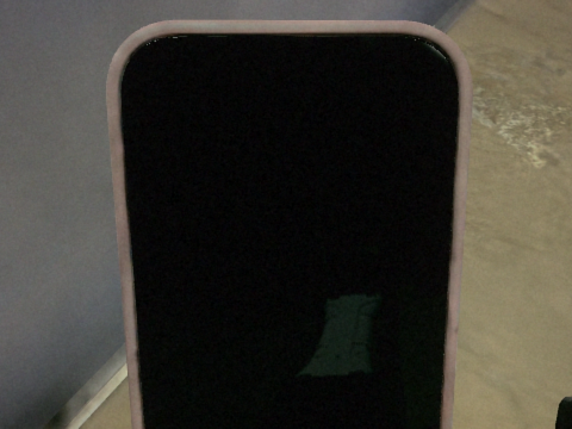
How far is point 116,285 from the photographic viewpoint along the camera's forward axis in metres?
0.264

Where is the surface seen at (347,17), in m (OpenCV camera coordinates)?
(0.041, -0.132, 0.324)

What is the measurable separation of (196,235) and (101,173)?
12.8cm

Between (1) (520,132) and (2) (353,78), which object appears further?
(1) (520,132)

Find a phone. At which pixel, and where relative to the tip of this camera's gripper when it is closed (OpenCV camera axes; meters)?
[281, 262], offset (0.003, -0.014, 0.034)

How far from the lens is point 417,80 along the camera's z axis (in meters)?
0.098

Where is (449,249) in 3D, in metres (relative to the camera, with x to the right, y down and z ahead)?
(0.036, 0.008, 0.105)

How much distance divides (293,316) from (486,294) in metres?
0.176

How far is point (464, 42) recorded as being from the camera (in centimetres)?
37.1

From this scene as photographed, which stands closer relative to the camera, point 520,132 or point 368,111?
point 368,111

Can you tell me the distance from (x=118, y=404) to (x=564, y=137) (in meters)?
0.305

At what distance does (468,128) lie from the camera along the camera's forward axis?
9.9 centimetres

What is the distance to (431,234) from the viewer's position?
10.4 cm

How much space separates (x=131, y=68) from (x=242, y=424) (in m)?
0.082

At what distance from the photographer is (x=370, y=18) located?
351 millimetres

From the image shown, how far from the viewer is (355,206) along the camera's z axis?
0.103m

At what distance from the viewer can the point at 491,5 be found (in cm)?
39.8

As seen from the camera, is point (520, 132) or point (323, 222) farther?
point (520, 132)
